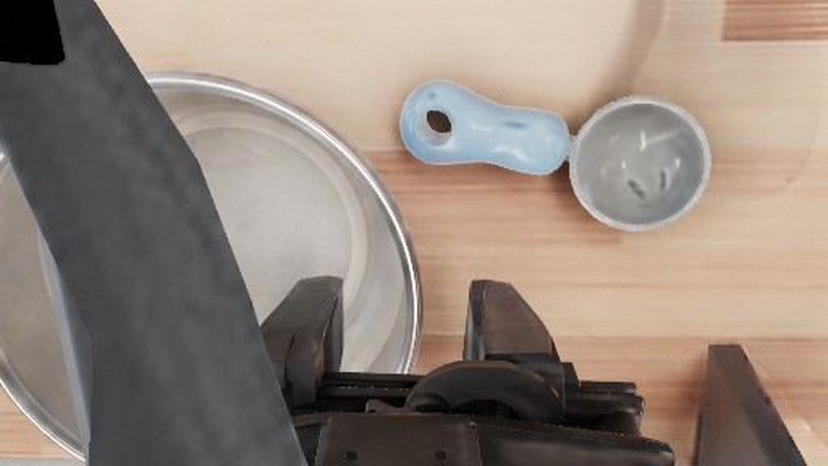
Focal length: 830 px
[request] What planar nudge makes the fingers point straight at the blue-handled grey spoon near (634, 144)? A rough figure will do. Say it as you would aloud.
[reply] Right seven centimetres; up three centimetres.
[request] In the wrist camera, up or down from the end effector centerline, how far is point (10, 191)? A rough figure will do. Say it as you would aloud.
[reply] Up three centimetres.
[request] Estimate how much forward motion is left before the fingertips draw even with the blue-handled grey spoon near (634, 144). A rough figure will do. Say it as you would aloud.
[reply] Four centimetres.
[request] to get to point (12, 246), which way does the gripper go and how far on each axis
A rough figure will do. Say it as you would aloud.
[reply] Left eleven centimetres; up one centimetre; forward two centimetres.
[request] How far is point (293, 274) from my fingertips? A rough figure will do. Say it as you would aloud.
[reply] Six centimetres.
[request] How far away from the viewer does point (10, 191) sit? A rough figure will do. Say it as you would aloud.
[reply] Twenty-one centimetres.
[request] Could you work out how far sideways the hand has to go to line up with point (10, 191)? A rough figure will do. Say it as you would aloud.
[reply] Left ten centimetres.
